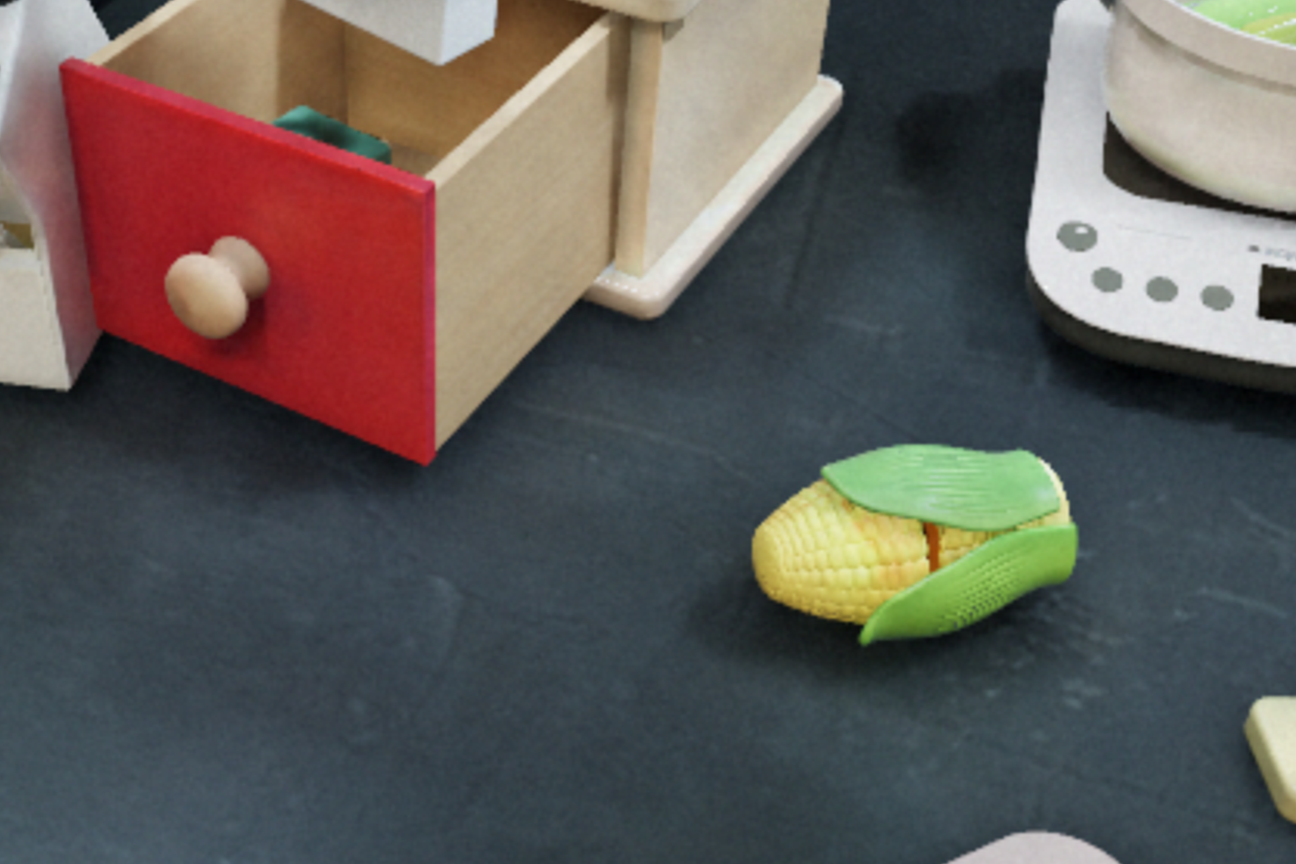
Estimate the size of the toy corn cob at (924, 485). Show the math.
Real size ≈ 5.9 cm
Opposite edges: (826, 479), (1059, 495)
Size in the image = √((1059 - 826)² + (495 - 479)²) = 234 px
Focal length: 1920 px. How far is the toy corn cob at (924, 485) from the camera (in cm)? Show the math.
Depth = focal length · real size / size in the image = 1920 · 5.9 / 234 = 48.4 cm
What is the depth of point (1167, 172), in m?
0.571
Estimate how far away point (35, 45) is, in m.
0.500
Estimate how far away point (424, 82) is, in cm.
61.4
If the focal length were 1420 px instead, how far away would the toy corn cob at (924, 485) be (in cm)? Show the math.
Depth = focal length · real size / size in the image = 1420 · 5.9 / 234 = 35.8 cm
